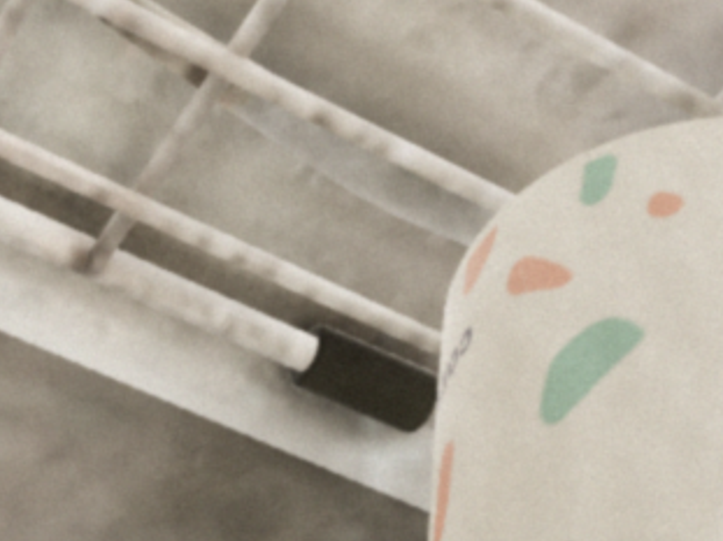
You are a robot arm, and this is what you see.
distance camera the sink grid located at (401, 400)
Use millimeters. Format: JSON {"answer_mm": 285}
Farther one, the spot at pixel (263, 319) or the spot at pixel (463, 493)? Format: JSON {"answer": "spot at pixel (263, 319)"}
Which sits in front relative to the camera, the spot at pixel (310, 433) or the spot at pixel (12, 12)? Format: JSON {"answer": "spot at pixel (12, 12)"}
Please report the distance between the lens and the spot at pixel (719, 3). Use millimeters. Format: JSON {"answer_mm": 262}
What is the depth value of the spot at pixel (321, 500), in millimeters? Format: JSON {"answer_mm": 289}
